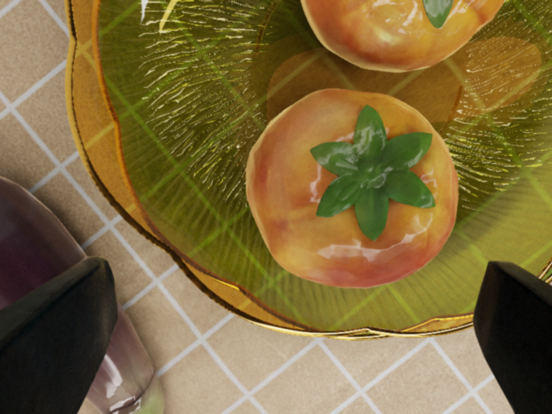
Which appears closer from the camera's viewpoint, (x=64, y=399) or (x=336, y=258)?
(x=64, y=399)

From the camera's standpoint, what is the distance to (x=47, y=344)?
0.307 feet

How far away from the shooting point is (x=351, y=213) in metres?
0.15

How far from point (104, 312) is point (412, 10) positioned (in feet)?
0.46

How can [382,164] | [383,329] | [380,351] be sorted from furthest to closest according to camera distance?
[380,351] → [383,329] → [382,164]

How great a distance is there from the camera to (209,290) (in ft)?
0.59

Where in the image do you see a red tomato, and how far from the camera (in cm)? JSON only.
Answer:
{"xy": [330, 161], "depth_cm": 14.8}

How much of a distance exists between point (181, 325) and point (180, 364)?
0.78 inches

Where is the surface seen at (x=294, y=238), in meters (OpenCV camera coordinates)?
(0.007, 0.011, 0.153)

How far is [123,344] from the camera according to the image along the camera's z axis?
21.2 cm

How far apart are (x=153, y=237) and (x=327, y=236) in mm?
74

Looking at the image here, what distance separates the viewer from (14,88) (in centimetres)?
23.1

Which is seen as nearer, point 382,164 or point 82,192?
point 382,164

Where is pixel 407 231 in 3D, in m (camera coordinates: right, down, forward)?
(0.046, 0.008, 0.149)

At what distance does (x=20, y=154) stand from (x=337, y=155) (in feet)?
0.58

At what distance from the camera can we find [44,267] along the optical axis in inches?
7.81

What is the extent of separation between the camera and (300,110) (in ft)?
0.51

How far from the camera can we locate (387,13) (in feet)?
0.51
